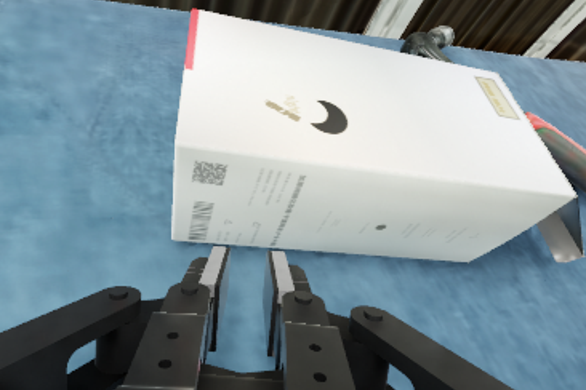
distance camera to the white cardboard box: 19.0 centimetres
width of the white cardboard box: 12.3 centimetres
